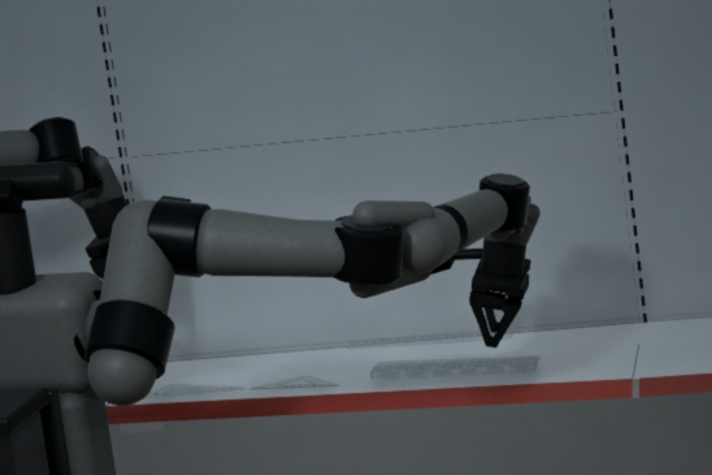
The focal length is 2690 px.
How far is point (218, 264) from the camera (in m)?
3.172
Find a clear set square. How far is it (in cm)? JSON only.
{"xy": [225, 388], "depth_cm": 362.6}
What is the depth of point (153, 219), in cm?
317.6
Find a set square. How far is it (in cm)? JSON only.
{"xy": [278, 384], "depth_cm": 362.5}
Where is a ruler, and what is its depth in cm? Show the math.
Position in the image: (382, 365)
Edges: (374, 366), (538, 360)
Size in the image = sqrt((538 - 374)^2 + (366 - 360)^2) = 164 px
Real size: about 22.4 cm
Depth = focal length * real size / size in the image = 2690 * 22.4 / 164 = 367.4 cm
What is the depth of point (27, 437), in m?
3.100
